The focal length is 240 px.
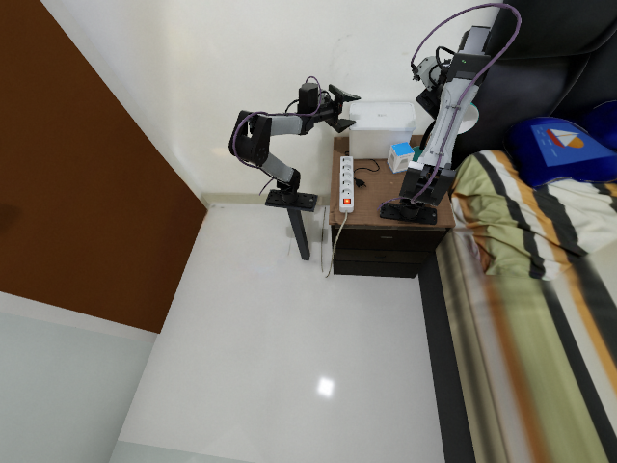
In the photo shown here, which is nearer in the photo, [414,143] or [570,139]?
[570,139]

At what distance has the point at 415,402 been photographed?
1.06 meters

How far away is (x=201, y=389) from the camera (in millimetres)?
1176

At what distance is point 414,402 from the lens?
1063 mm

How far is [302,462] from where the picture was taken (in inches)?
39.38

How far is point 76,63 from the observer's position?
0.89m

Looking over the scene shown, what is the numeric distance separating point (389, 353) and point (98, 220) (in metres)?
1.40

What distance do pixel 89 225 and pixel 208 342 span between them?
76.8 centimetres

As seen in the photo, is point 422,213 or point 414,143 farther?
point 414,143

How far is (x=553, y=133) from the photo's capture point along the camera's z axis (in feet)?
2.81

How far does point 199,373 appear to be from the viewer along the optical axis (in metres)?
1.21

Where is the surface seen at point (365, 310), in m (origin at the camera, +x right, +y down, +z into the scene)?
(0.301, 0.413, 1.286)

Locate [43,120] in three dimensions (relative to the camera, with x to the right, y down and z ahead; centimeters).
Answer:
(-86.2, -36.3, 79.8)

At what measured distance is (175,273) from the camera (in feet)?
4.76

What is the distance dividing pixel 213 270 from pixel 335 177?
3.129 ft

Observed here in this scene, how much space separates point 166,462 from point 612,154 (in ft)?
6.73

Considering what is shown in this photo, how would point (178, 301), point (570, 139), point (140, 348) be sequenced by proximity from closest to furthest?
point (570, 139)
point (140, 348)
point (178, 301)
